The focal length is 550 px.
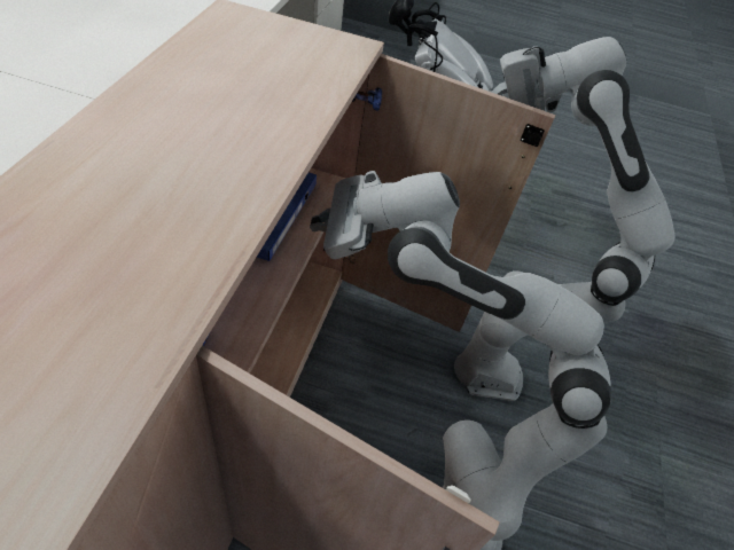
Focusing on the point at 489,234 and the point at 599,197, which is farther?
the point at 599,197

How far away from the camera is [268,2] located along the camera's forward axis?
164.4 cm

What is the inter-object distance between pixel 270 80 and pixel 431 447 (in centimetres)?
108.4

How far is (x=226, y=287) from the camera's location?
2.515 feet

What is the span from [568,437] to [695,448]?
926mm

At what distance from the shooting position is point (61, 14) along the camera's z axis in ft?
4.765

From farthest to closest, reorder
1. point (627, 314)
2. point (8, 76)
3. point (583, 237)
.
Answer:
1. point (583, 237)
2. point (627, 314)
3. point (8, 76)

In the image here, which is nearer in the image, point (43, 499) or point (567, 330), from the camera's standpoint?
point (43, 499)

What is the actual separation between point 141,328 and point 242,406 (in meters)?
0.169

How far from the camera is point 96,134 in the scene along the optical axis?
943mm

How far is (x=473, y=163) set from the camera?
1374mm

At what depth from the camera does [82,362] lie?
2.184 ft

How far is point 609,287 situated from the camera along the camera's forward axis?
4.052 feet

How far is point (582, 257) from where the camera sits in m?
2.195

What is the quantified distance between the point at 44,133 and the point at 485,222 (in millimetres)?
1054

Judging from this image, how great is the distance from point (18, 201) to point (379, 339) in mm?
1186

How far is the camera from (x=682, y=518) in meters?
1.552

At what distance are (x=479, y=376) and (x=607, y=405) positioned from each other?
2.375 feet

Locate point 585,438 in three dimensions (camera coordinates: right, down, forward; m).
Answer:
(0.417, 0.312, 1.052)

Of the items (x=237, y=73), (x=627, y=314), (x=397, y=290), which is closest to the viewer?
(x=237, y=73)

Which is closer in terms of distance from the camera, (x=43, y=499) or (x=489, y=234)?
(x=43, y=499)

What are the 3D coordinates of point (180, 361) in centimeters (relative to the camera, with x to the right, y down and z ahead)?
(-23.1, 10.7, 68.3)

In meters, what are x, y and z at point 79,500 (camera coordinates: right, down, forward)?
(-0.295, 0.231, 0.566)
